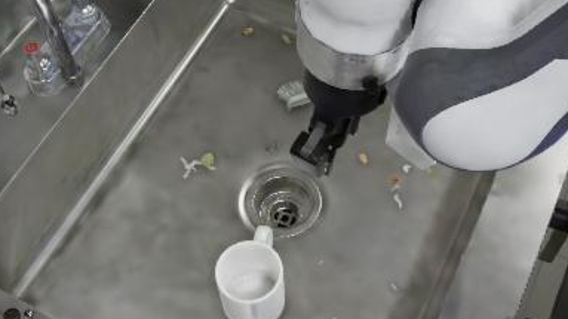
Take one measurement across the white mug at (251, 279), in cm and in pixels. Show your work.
Actual size ~ 8.2 cm
Opposite edges: (218, 289), (283, 270)
Size in pixels = sqrt((283 - 218)**2 + (289 - 270)**2) = 68 px
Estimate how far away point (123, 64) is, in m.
1.040
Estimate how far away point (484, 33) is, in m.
0.401
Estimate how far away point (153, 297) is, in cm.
99.7
